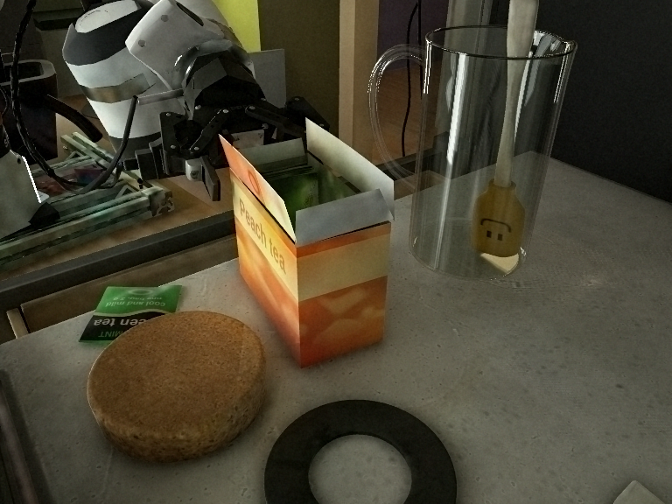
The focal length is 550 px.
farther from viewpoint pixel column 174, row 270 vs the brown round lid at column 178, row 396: Pixel column 174, row 270.
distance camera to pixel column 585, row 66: 0.667 metres.
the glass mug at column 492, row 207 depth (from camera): 0.455 metres.
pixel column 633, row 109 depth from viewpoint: 0.637 metres.
